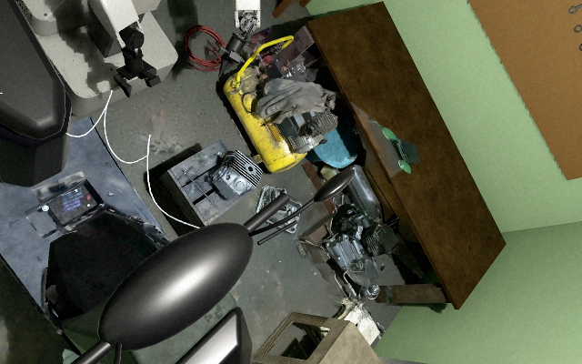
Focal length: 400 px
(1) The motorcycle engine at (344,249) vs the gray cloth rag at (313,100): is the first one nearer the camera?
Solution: No.
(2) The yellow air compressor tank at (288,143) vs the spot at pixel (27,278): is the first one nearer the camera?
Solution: No.
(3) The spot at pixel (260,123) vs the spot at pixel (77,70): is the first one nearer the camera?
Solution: No.
